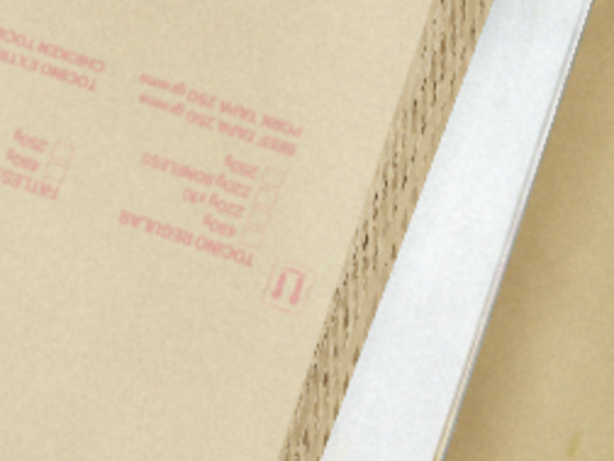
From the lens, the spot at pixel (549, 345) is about 178cm away.
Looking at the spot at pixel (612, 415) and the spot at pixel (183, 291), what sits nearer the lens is the spot at pixel (183, 291).
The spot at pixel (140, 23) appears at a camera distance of 86cm.
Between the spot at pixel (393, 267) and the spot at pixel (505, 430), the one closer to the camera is the spot at pixel (393, 267).
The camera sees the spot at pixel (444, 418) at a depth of 103cm.
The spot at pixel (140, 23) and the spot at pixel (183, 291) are 12cm apart.
